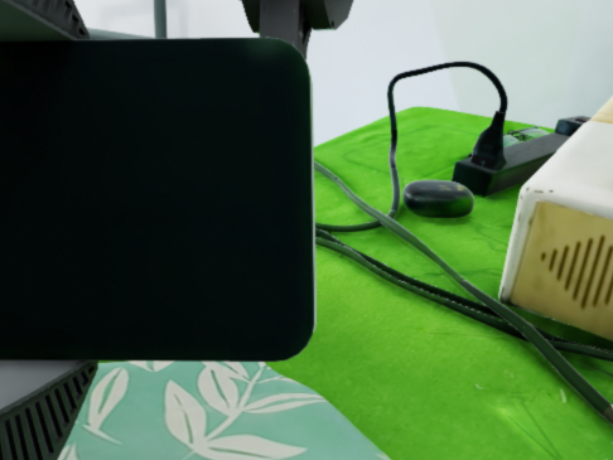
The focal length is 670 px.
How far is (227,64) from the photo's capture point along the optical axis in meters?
0.173

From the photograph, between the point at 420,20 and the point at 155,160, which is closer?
the point at 155,160

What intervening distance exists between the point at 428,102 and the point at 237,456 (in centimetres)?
83.6

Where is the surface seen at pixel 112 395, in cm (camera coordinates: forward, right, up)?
(31.3, -9.0, -7.7)

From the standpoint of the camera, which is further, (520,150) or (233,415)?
(520,150)

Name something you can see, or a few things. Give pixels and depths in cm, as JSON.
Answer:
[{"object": "black cord", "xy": [317, 232], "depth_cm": 48.8}, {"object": "black earbud case", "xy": [437, 195], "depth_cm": 52.0}]

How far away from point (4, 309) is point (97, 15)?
151.1 centimetres

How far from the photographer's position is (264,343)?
0.175 meters

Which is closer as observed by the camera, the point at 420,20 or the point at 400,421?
the point at 400,421

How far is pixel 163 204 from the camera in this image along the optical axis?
0.176 meters

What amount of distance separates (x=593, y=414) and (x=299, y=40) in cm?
25.9

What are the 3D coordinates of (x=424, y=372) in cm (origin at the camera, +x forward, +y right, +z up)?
(34.7, 6.2, -7.5)

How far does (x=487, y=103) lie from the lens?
3.173 ft

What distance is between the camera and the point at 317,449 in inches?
11.27

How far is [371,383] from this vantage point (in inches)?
13.26

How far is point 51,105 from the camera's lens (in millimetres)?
178

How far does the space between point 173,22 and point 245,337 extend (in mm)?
1311

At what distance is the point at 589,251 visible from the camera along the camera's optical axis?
357 mm
